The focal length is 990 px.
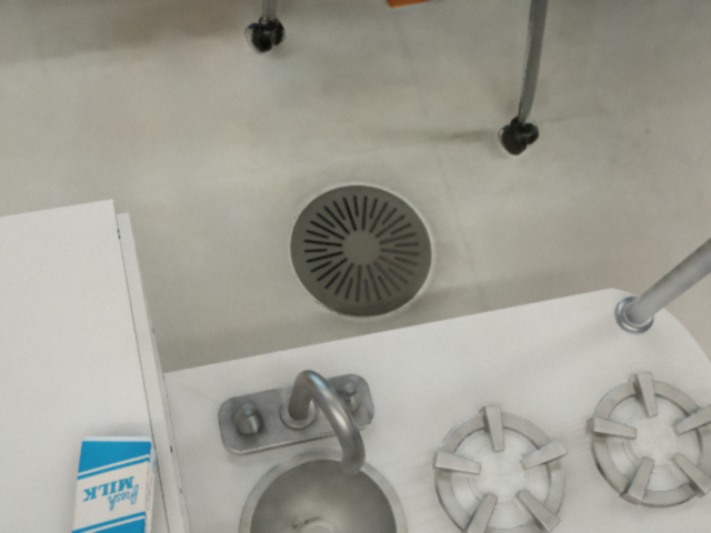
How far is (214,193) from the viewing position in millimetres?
1589

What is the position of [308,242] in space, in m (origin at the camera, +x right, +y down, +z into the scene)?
(-0.075, -0.038, 1.573)

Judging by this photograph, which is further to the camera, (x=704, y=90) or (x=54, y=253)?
(x=704, y=90)

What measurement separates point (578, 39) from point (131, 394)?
138.2 centimetres

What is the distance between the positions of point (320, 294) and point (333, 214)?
140 mm

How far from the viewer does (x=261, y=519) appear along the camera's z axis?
38.98 inches

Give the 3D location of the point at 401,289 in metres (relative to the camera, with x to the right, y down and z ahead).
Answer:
(0.072, 0.036, 1.561)

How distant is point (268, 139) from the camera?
1639mm

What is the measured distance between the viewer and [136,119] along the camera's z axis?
1.625m

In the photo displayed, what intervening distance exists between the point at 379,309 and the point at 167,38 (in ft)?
1.960

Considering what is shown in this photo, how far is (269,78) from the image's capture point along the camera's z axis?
1.684m

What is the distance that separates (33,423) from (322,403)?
0.991 feet

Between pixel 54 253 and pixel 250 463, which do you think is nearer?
pixel 54 253

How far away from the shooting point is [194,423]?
99.5cm

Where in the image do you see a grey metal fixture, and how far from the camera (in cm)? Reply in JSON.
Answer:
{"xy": [242, 422], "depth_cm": 95.6}

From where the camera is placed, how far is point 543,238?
162.6cm

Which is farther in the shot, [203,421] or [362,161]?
[362,161]

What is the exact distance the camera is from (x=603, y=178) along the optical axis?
1684mm
